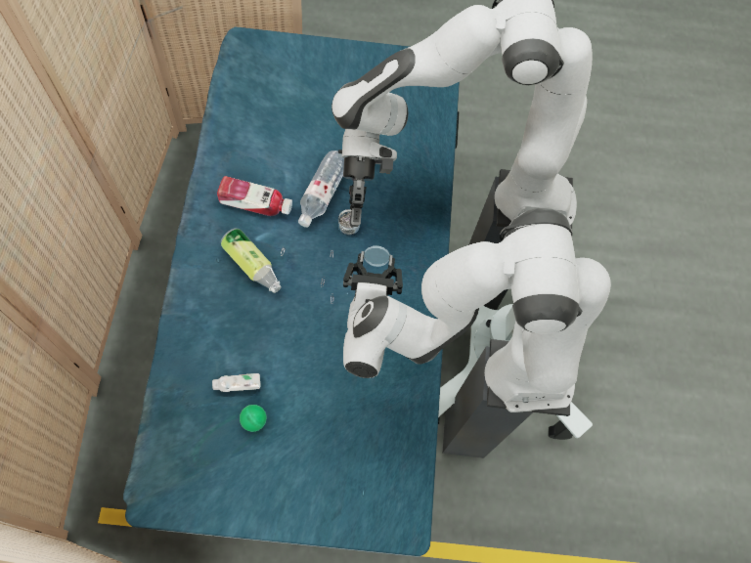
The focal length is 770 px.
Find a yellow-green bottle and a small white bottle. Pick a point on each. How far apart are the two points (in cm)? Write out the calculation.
Yellow-green bottle: pixel (241, 245), depth ≈ 193.9 cm
Small white bottle: pixel (249, 380), depth ≈ 183.5 cm
Offset in the image plane ≈ 33.0 cm
Depth offset = 193.9 - 183.5 = 10.4 cm
Total distance = √(offset in the image plane² + depth offset²) = √(33.0² + 10.4²) = 34.6 cm
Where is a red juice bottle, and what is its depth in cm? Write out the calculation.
Position in the image: (242, 197)
Opposite edges: (218, 188), (282, 205)
Apparent span = √((282 - 218)² + (205 - 188)²) = 66 px
True span ≈ 17.1 cm
Depth = focal length × true span / apparent span = 770 × 17.1 / 66 = 199.5 cm
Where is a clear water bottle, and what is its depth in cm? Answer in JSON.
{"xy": [331, 177], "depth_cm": 203.4}
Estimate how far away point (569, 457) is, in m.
2.588
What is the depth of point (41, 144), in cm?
192.4
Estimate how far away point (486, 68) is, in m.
3.194
